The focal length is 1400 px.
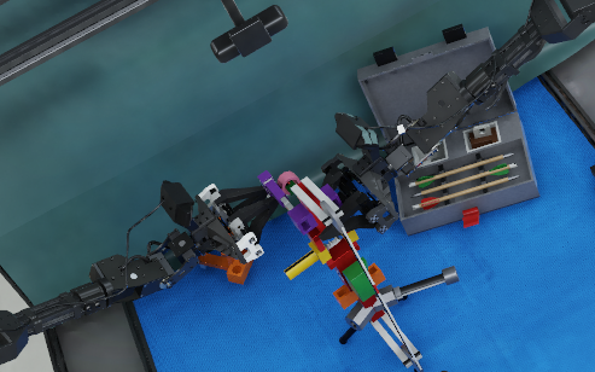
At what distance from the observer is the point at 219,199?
7.054 feet

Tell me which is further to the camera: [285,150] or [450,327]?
[285,150]

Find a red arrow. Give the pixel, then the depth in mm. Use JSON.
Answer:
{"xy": [425, 204], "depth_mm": 2384}

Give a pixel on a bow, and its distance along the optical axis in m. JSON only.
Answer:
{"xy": [314, 202], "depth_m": 1.986}

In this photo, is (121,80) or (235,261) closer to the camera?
(121,80)

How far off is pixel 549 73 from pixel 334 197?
0.650 m

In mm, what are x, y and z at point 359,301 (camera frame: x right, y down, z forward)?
(98, 183, 2220)

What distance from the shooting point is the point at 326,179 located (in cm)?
209.9

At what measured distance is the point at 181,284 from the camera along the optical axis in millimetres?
2541

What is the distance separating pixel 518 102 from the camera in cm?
252.3

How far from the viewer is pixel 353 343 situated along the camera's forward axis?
2.304 meters

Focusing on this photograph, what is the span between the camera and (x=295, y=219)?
6.721ft

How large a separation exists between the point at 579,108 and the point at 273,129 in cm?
53.8

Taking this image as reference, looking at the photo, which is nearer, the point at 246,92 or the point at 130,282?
the point at 130,282

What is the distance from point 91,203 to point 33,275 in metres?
0.183

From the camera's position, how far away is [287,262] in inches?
97.56

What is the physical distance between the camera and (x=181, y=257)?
2115mm

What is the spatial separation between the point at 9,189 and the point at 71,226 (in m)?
0.146

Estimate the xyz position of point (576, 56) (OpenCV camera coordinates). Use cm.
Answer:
(50.9, -23.7, 254.7)
